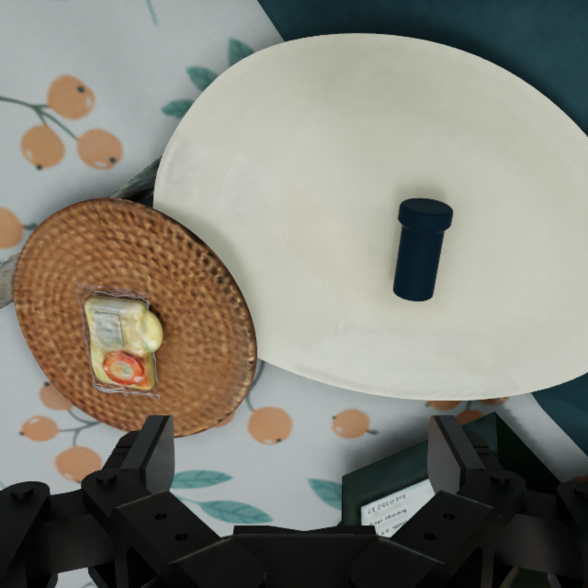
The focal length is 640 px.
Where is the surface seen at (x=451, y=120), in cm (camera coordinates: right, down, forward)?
(7.7, -8.5, 31.3)

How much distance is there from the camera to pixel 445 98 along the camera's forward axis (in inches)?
11.94

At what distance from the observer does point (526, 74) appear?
308 millimetres

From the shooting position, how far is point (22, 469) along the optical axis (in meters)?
0.40

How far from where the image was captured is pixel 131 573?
136 millimetres

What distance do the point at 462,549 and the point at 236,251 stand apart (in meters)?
0.24

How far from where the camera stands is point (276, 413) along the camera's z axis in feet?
1.27

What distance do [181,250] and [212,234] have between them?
2.6 cm

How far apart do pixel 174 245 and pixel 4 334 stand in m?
0.13

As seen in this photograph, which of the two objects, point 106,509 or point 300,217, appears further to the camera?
point 300,217

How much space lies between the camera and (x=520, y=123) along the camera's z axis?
30.2cm

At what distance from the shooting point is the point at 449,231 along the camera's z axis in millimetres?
339

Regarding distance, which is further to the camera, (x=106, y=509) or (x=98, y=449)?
(x=98, y=449)

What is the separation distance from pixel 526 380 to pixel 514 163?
0.12 meters

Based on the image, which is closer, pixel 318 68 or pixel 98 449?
pixel 318 68

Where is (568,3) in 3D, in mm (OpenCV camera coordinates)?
(126, -134, 295)

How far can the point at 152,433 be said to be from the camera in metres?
0.18
